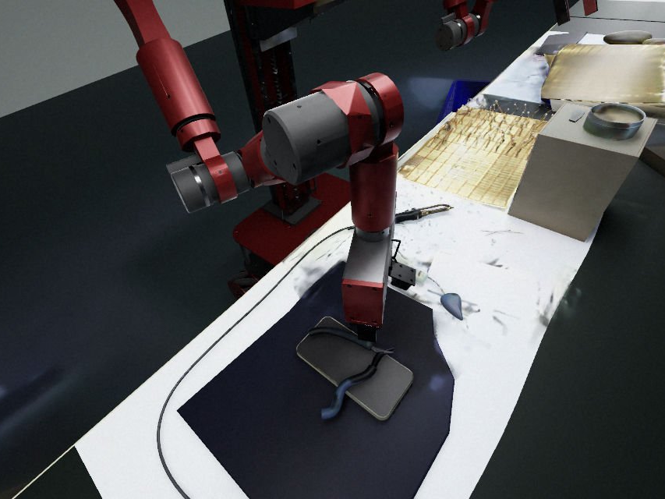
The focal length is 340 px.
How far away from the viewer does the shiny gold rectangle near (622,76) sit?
99.1 cm

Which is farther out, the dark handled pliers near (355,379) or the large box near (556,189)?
the large box

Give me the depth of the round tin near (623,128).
53.5 cm

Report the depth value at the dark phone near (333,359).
50.1 cm

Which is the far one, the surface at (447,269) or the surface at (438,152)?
the surface at (438,152)

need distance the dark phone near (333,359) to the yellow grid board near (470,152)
64.7 cm

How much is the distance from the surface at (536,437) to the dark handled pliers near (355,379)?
22.8 cm

